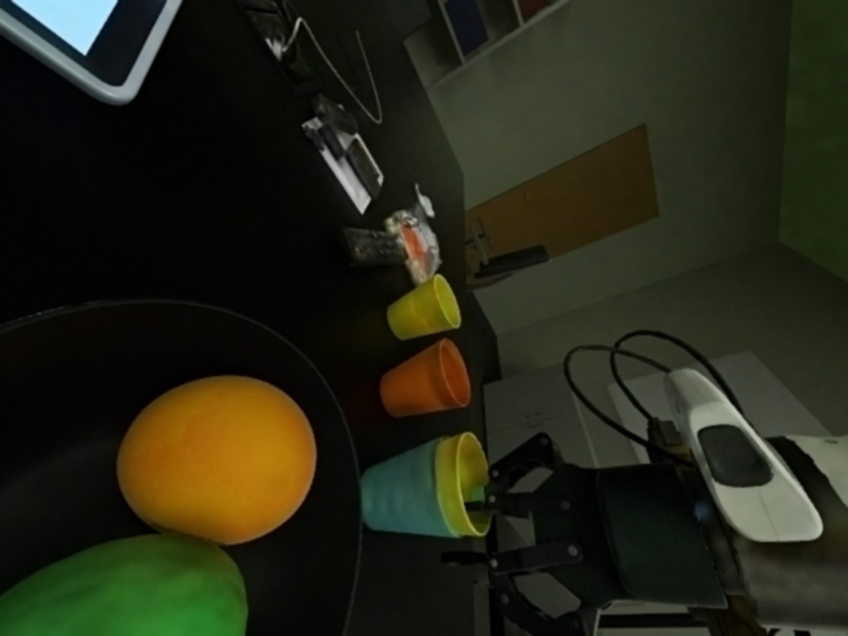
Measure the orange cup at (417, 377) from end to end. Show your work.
Actual span ~ 10.6 cm
Edge pixels: (380, 384), (466, 370)
Apparent span = sqrt((466 - 380)**2 + (384 - 370)**2) = 87 px
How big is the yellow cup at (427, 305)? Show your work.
Actual span ~ 10.5 cm
Edge pixels: (386, 316), (455, 299)
Apparent span = sqrt((455 - 386)**2 + (316 - 299)**2) = 71 px
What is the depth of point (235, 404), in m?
0.127
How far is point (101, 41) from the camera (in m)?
0.191
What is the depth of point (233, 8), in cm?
39.4
